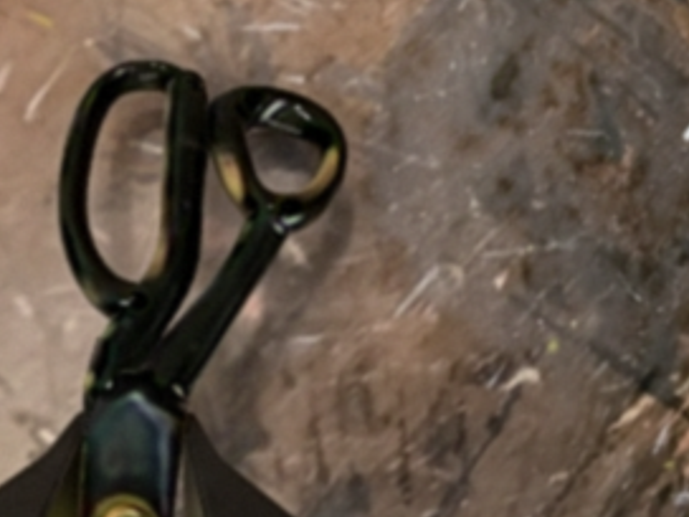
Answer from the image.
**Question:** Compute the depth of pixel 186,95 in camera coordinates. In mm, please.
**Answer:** 215 mm

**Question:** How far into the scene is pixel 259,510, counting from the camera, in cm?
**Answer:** 13.1 cm

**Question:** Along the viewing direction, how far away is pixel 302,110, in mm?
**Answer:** 222 mm

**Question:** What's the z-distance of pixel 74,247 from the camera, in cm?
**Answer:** 18.1 cm

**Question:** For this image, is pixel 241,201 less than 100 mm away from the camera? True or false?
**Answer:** false

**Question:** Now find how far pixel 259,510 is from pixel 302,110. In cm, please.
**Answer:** 12.9 cm

